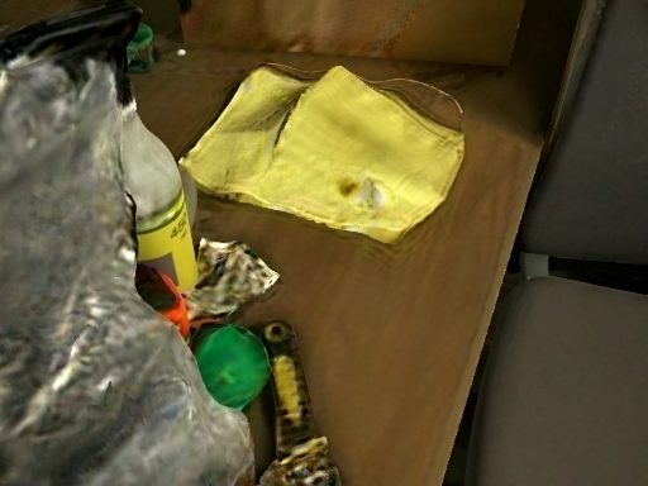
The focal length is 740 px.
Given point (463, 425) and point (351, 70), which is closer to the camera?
point (351, 70)

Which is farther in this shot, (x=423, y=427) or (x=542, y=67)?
(x=542, y=67)

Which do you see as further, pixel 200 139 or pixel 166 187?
pixel 200 139

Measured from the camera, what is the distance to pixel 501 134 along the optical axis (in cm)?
69.7

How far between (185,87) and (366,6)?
198mm

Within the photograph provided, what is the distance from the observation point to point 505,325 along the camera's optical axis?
2.358ft

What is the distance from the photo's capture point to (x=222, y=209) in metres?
0.628

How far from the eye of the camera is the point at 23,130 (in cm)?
38.0

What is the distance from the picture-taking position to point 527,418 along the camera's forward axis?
25.27 inches

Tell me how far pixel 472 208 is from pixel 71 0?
52.8cm

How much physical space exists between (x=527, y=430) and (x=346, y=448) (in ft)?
0.724

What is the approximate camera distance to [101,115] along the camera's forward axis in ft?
1.352

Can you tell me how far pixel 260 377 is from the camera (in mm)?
499

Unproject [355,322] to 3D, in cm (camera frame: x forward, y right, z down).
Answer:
(55.2, 2.3, 5.9)

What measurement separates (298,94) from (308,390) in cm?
31.0

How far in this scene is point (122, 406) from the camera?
38.6 centimetres

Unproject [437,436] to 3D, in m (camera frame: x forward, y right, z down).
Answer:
(0.492, 0.076, 0.129)
